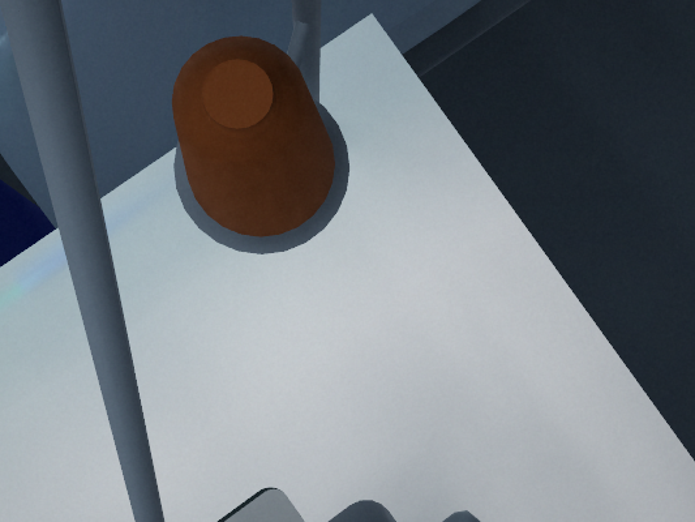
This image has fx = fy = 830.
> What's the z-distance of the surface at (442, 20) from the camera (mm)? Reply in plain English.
Close to 966 millimeters.
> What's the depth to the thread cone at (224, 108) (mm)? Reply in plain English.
About 259 millimeters.
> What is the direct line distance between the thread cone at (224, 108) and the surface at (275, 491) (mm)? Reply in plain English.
379 millimeters or so.
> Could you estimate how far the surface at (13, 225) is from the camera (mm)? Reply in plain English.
The depth is 1006 millimeters.
